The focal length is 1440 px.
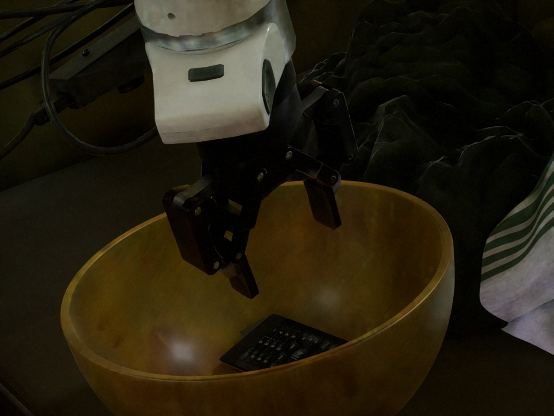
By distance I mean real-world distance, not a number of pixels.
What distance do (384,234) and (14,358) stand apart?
355 mm

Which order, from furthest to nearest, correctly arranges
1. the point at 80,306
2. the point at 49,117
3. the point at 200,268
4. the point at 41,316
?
the point at 41,316 → the point at 80,306 → the point at 200,268 → the point at 49,117

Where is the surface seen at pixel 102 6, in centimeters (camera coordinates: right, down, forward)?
(-10.9, -12.6, 90.3)

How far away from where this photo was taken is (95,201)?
1.44 meters

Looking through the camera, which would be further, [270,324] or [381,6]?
[381,6]

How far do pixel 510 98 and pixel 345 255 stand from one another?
286 mm

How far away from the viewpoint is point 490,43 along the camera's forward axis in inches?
53.27

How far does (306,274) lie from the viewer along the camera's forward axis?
1.13 metres

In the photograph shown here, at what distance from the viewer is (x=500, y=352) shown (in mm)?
1097

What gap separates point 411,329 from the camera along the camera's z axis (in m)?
0.92

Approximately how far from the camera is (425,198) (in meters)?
1.14

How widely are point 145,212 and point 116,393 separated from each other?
491 millimetres

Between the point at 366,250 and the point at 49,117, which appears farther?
the point at 366,250

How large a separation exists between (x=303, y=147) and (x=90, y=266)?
0.970 feet

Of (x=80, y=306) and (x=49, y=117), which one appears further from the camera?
(x=80, y=306)

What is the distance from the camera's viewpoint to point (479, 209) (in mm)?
1137

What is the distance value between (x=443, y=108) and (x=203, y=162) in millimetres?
393

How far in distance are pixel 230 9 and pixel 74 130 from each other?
77.6cm

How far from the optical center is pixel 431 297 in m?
0.93

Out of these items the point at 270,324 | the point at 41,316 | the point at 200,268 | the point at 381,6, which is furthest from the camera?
the point at 381,6

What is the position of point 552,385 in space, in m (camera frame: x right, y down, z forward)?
(0.201, 0.130, 1.053)

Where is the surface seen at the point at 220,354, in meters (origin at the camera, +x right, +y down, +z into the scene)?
(-0.043, 0.113, 1.111)

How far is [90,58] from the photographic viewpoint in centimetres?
91.3
